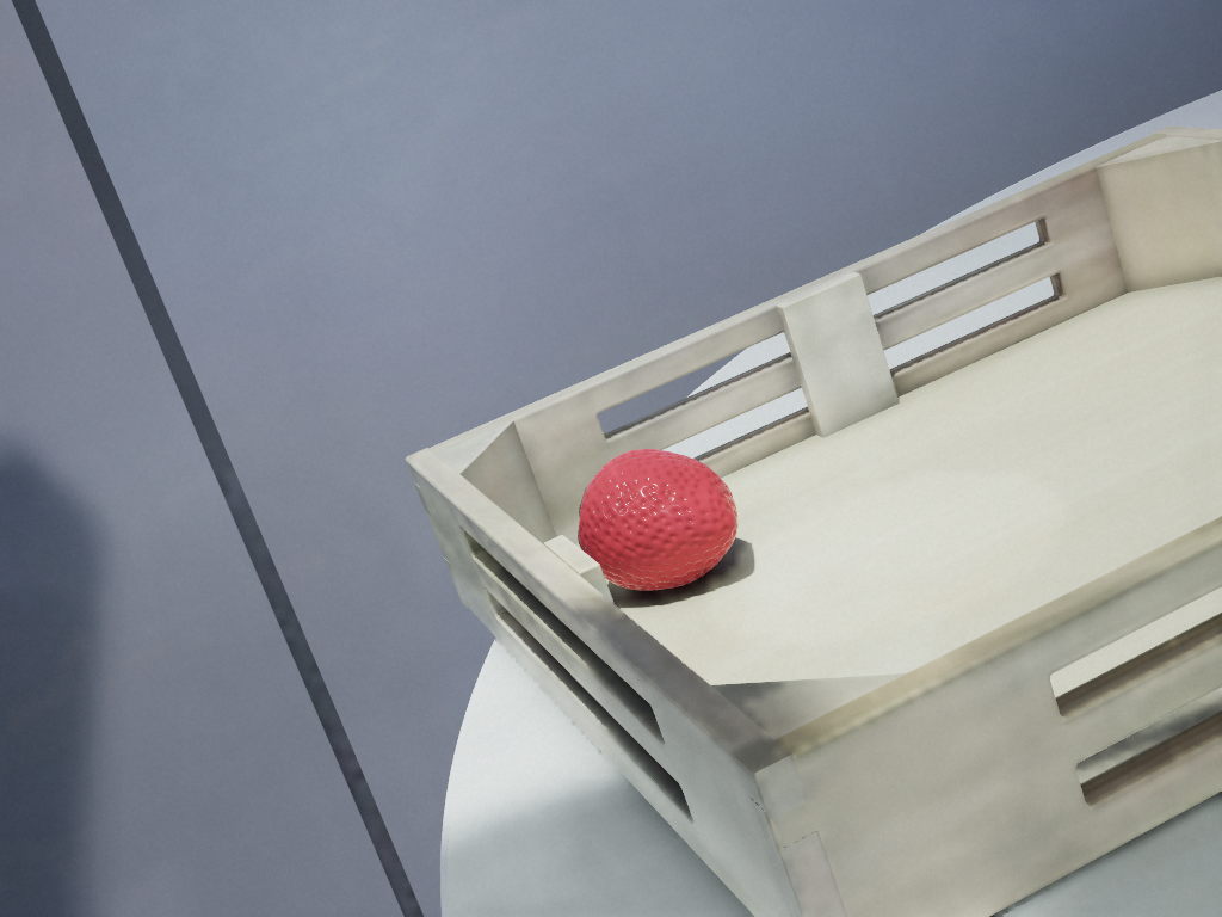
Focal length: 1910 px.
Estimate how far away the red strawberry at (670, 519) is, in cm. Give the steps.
Real span ≈ 4.6 cm
Edges: (579, 519), (737, 519)
Span in the image = 737 - 579 = 158 px
Distance from the camera = focal length · real span / span in the image = 1910 · 4.6 / 158 = 55.6 cm
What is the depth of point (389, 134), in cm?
126.2
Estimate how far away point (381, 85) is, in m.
1.254
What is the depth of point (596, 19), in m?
1.291
